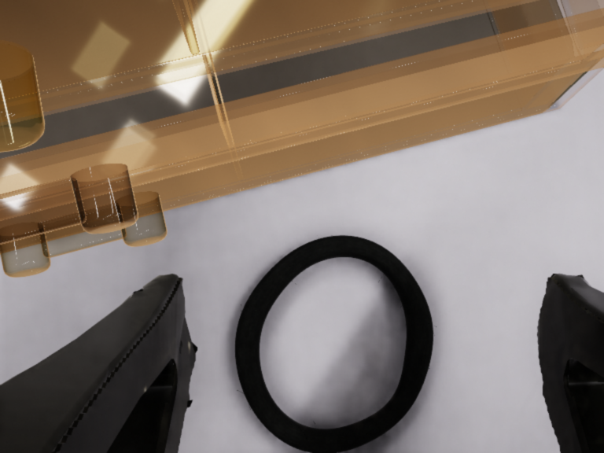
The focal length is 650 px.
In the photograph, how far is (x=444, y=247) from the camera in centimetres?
15.9

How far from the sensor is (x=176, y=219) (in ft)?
0.52

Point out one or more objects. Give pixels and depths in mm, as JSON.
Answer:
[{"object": "black ring", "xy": [387, 262], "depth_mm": 148}]

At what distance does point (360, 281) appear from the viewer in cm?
15.7

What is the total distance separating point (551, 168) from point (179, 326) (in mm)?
107

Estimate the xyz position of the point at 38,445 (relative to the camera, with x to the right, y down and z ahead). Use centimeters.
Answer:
(-2.2, 1.8, 5.5)

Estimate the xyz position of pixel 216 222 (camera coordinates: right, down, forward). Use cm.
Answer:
(-2.1, -0.1, 15.9)

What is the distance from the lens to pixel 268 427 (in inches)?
5.61

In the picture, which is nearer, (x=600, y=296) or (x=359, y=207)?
(x=600, y=296)

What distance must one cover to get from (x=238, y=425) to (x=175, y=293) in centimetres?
6.5

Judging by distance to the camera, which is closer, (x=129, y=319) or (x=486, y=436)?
(x=129, y=319)

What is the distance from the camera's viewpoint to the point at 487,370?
153mm

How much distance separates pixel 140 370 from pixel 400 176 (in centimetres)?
9.8

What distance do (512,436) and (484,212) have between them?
0.174 ft

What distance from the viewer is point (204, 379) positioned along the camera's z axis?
152 millimetres

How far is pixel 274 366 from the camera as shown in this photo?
15.3 centimetres

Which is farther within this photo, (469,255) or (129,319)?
(469,255)

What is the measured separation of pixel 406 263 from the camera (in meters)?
0.16
